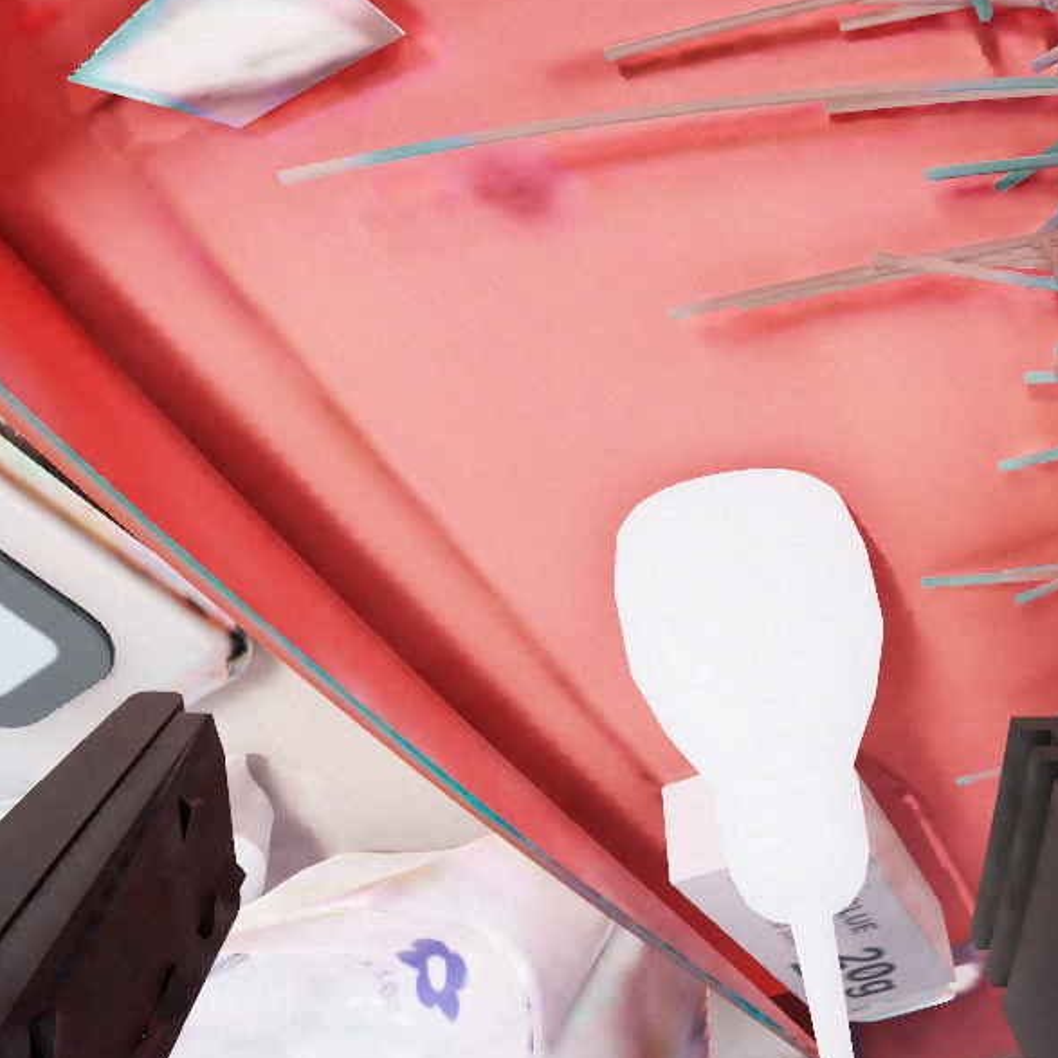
[INFO] width across the white glue bottle at pixel column 702, row 563: 35 mm
